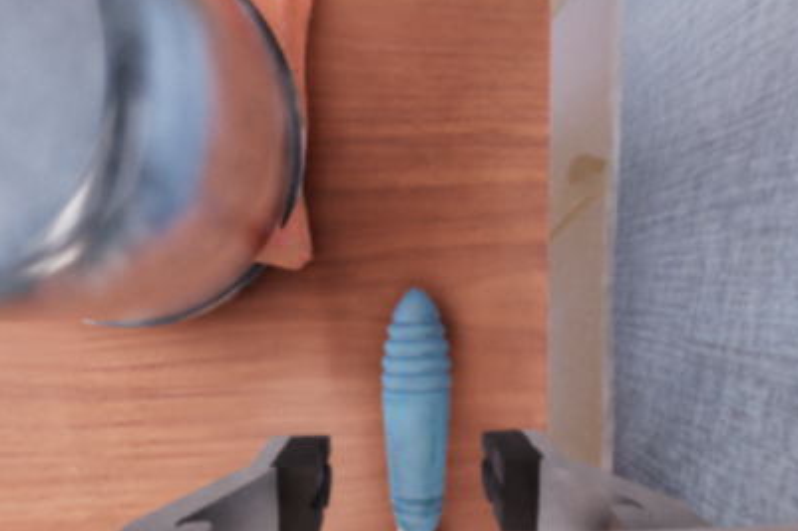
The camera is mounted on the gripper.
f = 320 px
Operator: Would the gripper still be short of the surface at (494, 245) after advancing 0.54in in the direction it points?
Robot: yes
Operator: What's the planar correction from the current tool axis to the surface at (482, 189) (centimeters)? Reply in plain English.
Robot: The sideways and vertical offset from the gripper's axis to the surface at (482, 189) is 2.8cm to the right and 8.0cm up.
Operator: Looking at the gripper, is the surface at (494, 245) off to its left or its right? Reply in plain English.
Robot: For alignment with the surface at (494, 245), the direction of travel is right.
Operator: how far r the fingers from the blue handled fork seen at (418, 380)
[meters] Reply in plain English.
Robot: The blue handled fork seen at (418, 380) lies roughly 0.021m from the fingertips.
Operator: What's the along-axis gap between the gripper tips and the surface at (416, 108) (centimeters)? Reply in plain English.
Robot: Along where the gripper points, the separation between its tips and the surface at (416, 108) is 2.8cm.
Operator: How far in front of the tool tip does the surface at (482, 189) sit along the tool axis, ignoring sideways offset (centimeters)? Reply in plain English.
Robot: Along where the gripper points, the separation between its tips and the surface at (482, 189) is 2.8cm.
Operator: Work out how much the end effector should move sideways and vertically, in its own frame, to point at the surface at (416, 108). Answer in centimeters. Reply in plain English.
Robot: The sideways and vertical offset from the gripper's axis to the surface at (416, 108) is 0.5cm to the right and 10.7cm up.
